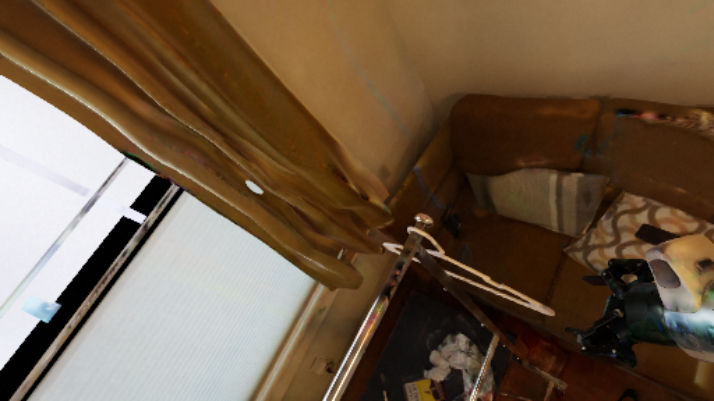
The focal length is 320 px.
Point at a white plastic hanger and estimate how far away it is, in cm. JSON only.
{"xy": [550, 312], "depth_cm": 56.9}
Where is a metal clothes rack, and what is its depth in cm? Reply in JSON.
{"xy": [359, 343], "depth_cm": 50.6}
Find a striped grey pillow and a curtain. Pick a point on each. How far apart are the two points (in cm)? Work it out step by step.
Striped grey pillow: pixel (555, 203), depth ≈ 146.7 cm
Curtain: pixel (209, 107), depth ≈ 97.2 cm
Offset in the image plane ≈ 139.4 cm
Depth offset = 146.7 - 97.2 = 49.5 cm
Straight-line distance = √(offset in the image plane² + depth offset²) = √(139.4² + 49.5²) = 147.9 cm
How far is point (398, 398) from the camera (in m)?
1.541
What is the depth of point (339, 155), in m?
1.483
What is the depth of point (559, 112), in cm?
142.7
